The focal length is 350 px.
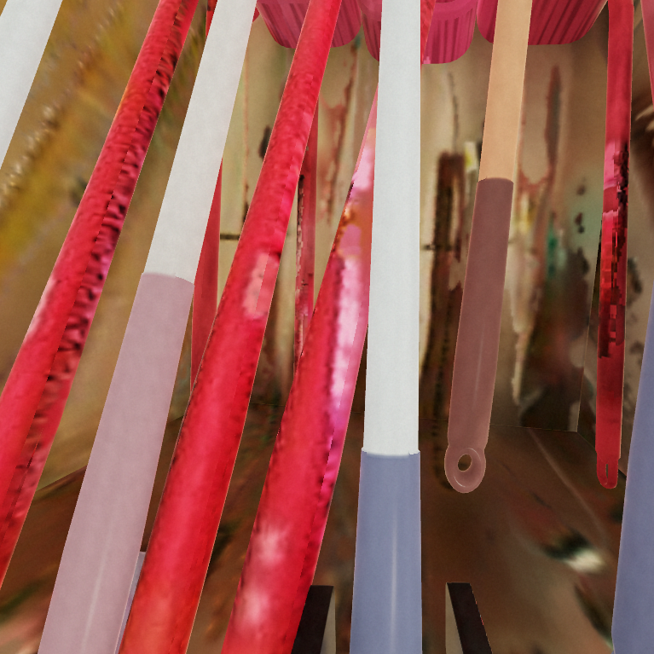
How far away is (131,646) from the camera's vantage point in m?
0.11

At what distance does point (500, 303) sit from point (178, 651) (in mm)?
172

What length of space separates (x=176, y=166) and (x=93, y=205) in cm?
4.0

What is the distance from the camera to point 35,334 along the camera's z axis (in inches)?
5.74

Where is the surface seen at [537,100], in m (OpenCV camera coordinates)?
(0.197, -0.208, 0.286)

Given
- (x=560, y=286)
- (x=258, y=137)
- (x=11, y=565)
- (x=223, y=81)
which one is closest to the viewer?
(x=223, y=81)

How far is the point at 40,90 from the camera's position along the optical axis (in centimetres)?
22.8

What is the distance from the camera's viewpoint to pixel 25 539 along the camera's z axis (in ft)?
0.65

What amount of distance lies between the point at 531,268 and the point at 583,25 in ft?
0.66

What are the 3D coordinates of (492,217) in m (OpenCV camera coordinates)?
(0.080, -0.052, 0.151)

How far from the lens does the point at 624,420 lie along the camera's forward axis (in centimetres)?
22.8

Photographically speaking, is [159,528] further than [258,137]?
No

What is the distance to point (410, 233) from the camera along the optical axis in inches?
4.14

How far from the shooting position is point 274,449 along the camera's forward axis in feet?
0.36

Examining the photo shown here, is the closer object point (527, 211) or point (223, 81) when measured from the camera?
point (223, 81)

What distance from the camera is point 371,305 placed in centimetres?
10.6

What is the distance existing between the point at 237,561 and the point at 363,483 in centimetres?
11.1

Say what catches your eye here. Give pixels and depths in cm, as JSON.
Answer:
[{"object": "red brush", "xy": [252, 281], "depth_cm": 13.9}]
